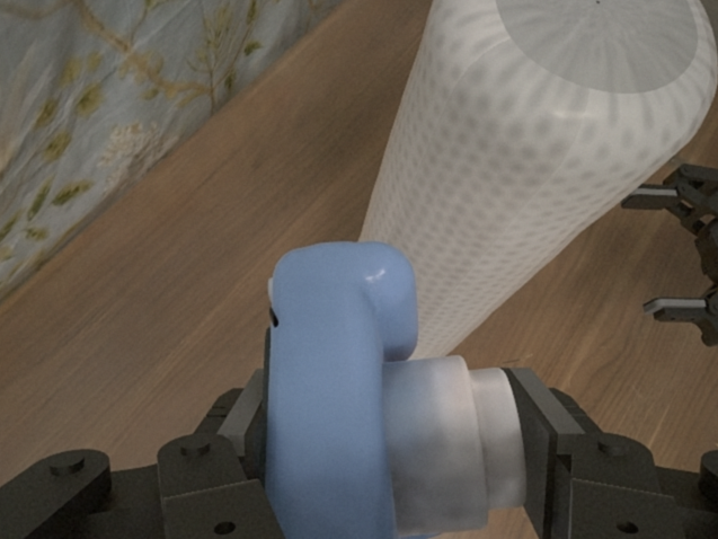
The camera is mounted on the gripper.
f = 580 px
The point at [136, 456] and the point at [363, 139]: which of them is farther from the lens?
The point at [363, 139].
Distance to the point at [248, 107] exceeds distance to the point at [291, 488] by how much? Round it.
24 inches.
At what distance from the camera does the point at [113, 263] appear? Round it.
24 inches.
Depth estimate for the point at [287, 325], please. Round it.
5 inches.
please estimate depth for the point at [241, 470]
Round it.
3 inches.
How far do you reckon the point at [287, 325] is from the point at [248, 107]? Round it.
26 inches.
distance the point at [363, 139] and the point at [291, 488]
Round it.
26 inches.
